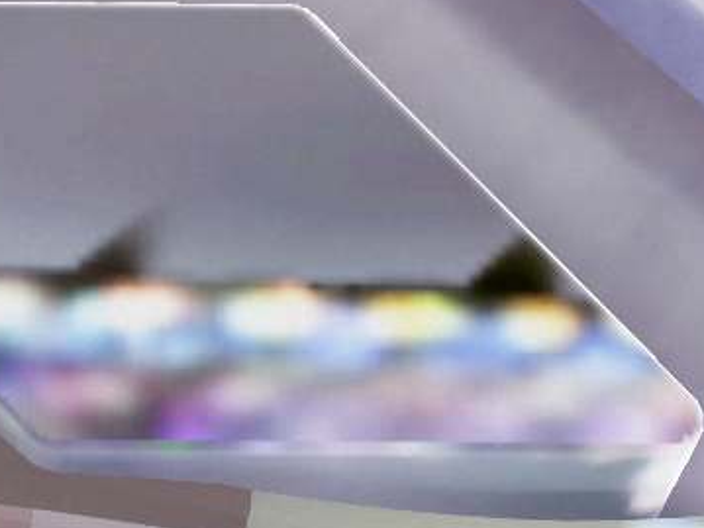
Prompt: Depth of point (x=244, y=230) from the viewer?
Response: The distance between the lens and point (x=244, y=230) is 0.284 metres.

Prompt: what is distance of point (x=350, y=152) to the camera
Response: The distance between the camera and point (x=350, y=152) comes out to 0.294 metres.

Prompt: please estimate depth for point (x=487, y=487)
Response: Point (x=487, y=487) sits 0.280 metres from the camera.

